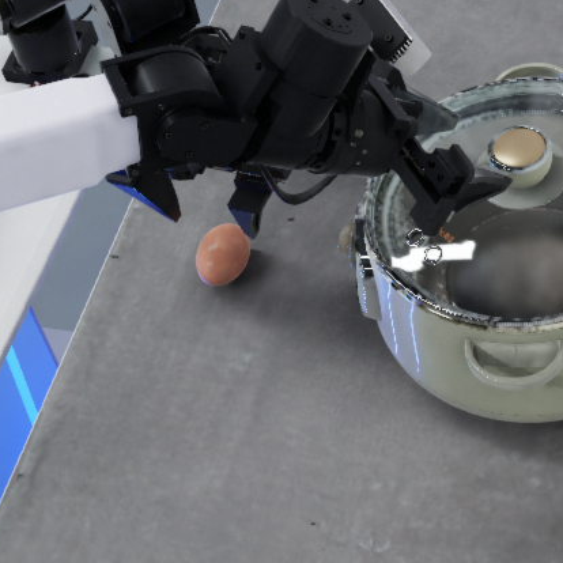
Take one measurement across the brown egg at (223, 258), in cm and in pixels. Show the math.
Physical size ≈ 5.0 cm
Endpoints: (223, 224), (223, 284)
Size in pixels = 284 - 224 = 60 px
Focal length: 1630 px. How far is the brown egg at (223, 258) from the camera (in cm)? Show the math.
Distance from the camera = focal length · physical size / size in pixels = 1630 · 5.0 / 60 = 135.8 cm
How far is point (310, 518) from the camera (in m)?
1.213
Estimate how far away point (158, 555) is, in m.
1.217
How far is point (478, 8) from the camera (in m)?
1.530
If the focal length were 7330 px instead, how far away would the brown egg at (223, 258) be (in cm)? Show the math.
Distance from the camera = focal length · physical size / size in pixels = 7330 · 5.0 / 60 = 610.8 cm
